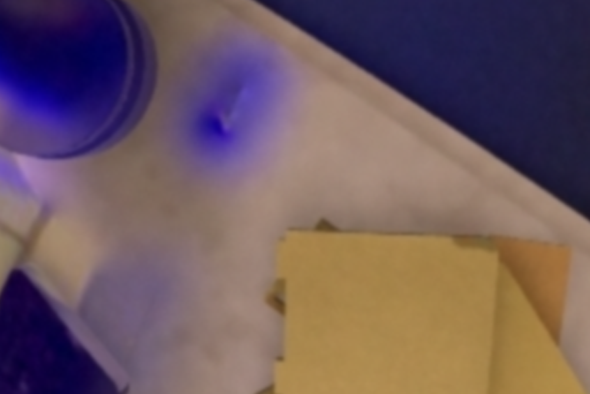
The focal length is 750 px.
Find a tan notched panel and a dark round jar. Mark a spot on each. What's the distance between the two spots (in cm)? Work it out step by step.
Tan notched panel: pixel (367, 362), depth ≈ 24.6 cm
Dark round jar: pixel (51, 97), depth ≈ 22.0 cm
Offset in the image plane ≈ 13.2 cm
Depth offset = 24.6 - 22.0 = 2.6 cm
Distance = √(offset in the image plane² + depth offset²) = √(13.2² + 2.6²) = 13.5 cm
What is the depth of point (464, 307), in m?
0.242
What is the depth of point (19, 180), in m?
0.257
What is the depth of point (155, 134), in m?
0.257
